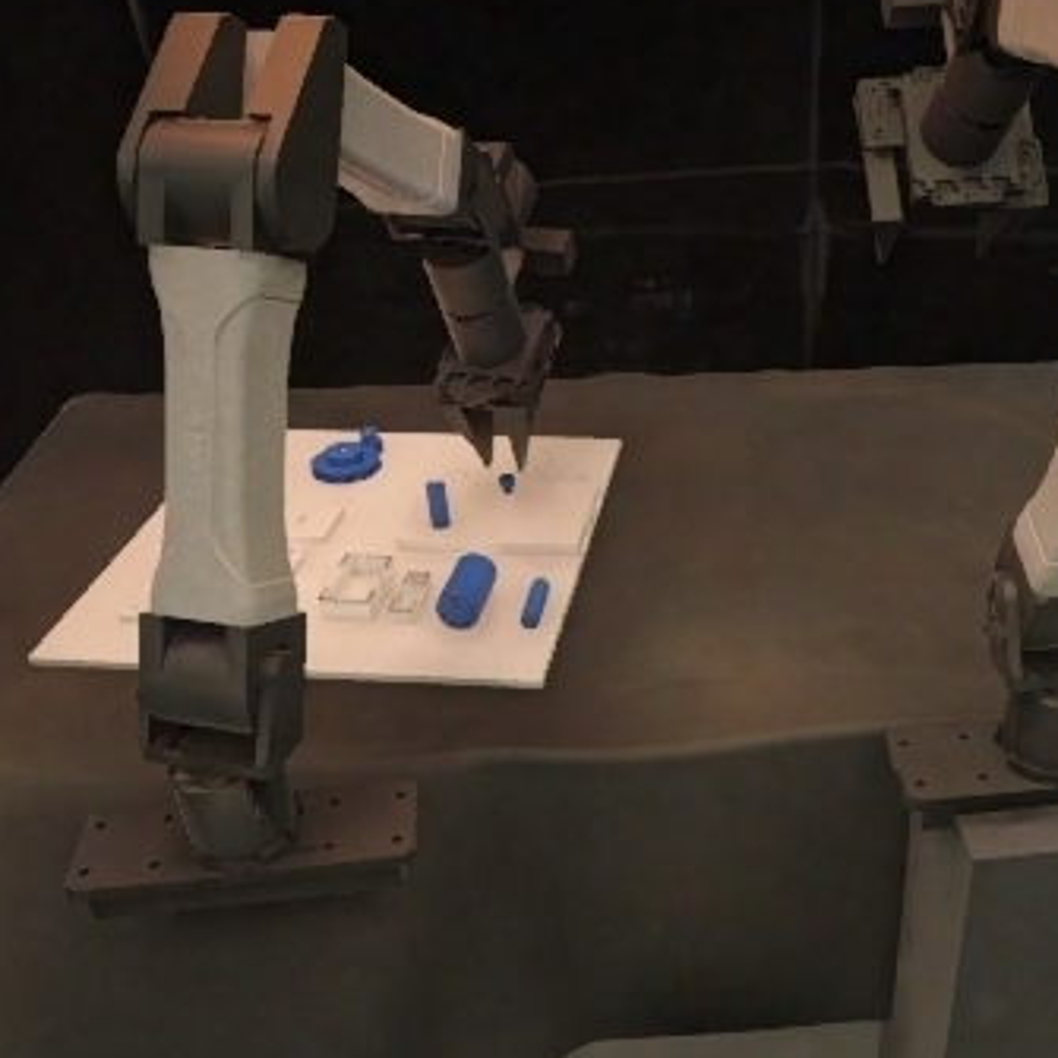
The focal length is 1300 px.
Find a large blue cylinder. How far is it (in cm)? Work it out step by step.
Pixel: (468, 601)
Edges: (448, 628), (484, 555)
Span in pixels = √((484 − 448)² + (628 − 555)²) = 81 px
Real span ≈ 6.5 cm
Depth = focal length × real span / span in pixels = 1300 × 6.5 / 81 = 104.3 cm
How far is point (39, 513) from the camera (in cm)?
114.4
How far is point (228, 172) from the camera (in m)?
0.65
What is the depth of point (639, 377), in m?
1.34
